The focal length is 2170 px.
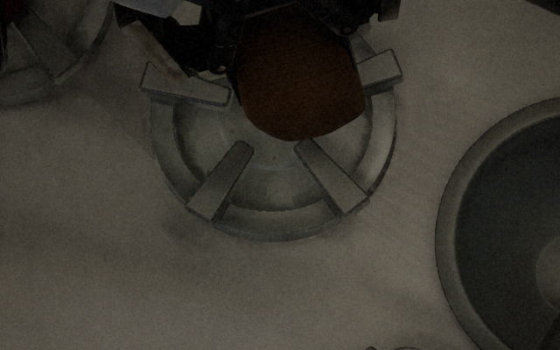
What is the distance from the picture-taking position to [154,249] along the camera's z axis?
1.14 m

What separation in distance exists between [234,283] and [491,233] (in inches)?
5.87

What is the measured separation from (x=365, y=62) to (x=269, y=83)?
0.11 metres

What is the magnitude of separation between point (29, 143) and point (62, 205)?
0.04 metres

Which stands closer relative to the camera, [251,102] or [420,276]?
[251,102]

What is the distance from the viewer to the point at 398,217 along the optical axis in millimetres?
1140

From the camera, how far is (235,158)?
3.696 feet

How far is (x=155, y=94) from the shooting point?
113.9 centimetres

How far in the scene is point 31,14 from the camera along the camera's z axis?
3.789ft

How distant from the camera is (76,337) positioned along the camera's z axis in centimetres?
112.4

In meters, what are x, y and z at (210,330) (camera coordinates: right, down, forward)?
(-0.036, 0.081, 1.124)

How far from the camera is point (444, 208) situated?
1138 mm

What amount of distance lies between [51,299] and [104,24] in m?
0.15

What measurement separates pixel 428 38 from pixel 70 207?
21.3 cm

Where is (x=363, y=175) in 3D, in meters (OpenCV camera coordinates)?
(0.044, 0.000, 1.135)

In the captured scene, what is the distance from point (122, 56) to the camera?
1.17 m

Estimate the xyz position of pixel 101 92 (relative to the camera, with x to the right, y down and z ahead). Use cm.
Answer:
(-9.6, -4.5, 116.7)

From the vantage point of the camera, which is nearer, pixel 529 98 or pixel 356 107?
pixel 356 107

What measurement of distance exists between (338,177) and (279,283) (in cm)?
6.4

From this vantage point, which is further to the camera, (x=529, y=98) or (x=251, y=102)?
(x=529, y=98)

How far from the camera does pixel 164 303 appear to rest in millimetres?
1129
